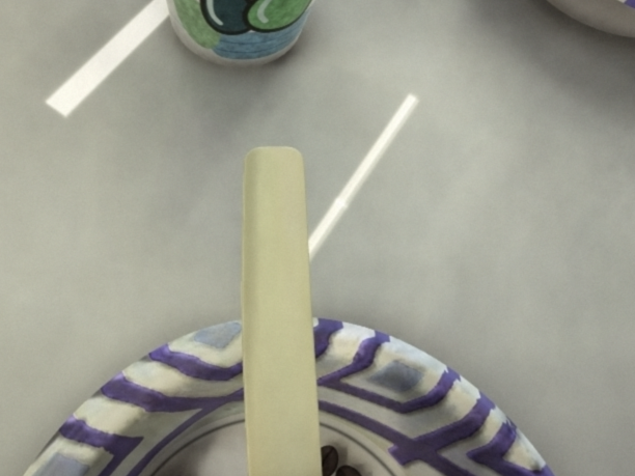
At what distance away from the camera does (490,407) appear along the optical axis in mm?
139

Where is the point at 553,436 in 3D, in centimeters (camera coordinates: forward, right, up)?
(17.9, 7.6, -6.5)

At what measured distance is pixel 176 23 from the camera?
0.607ft

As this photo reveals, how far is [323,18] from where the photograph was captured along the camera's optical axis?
21.4cm

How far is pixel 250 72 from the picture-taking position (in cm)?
19.8

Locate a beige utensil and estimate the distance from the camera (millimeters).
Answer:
(269, 180), 91 millimeters

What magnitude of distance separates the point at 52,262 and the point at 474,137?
0.17 metres

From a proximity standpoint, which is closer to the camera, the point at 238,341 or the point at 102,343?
the point at 238,341

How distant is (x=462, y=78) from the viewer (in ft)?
0.72

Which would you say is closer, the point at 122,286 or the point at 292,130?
the point at 122,286

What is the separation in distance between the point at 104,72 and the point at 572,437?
8.43 inches

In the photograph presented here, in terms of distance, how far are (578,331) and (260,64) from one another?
15.7 cm

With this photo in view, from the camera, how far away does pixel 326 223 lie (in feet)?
0.60

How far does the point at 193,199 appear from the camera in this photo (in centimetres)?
17.6

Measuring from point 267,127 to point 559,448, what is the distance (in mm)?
150

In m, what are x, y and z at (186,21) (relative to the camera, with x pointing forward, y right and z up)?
(0.176, -0.050, 0.083)

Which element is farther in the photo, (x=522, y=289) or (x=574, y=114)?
(x=574, y=114)

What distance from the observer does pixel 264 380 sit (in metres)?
0.09
